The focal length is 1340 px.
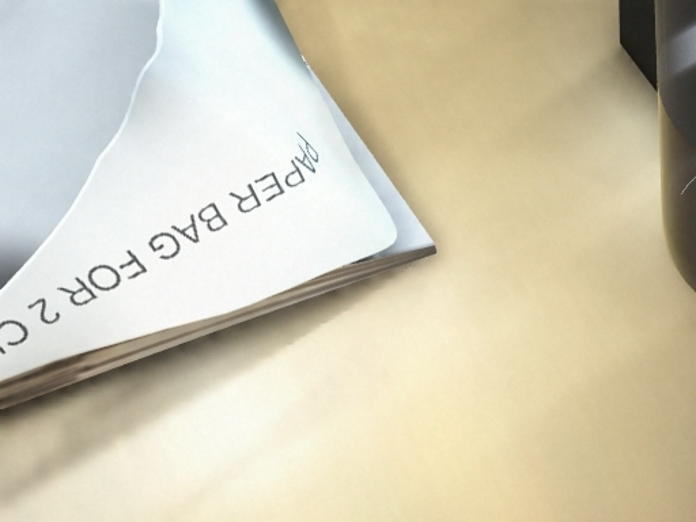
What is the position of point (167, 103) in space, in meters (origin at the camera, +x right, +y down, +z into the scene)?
(-0.059, -0.051, 0.440)

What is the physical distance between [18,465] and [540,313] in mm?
202

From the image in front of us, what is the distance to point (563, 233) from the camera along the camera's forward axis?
0.509 meters

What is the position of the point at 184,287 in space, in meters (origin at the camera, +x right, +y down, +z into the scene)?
(-0.056, 0.009, 0.464)

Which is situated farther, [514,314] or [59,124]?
[59,124]

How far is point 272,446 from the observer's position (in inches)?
19.05

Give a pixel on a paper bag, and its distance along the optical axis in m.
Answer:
[253, 208], 0.470 m

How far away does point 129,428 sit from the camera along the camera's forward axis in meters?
0.501

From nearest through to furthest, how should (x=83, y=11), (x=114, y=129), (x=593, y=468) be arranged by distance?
(x=593, y=468)
(x=114, y=129)
(x=83, y=11)

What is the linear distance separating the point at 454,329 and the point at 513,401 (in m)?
0.037

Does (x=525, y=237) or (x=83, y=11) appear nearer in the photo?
(x=525, y=237)

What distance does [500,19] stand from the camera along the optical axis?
577 mm

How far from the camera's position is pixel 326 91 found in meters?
0.563

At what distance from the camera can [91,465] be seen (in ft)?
1.624

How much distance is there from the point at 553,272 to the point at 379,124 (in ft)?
0.345

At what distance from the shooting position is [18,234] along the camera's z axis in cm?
51.4

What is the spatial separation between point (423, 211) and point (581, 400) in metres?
0.104

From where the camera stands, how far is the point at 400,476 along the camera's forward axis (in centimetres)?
46.7
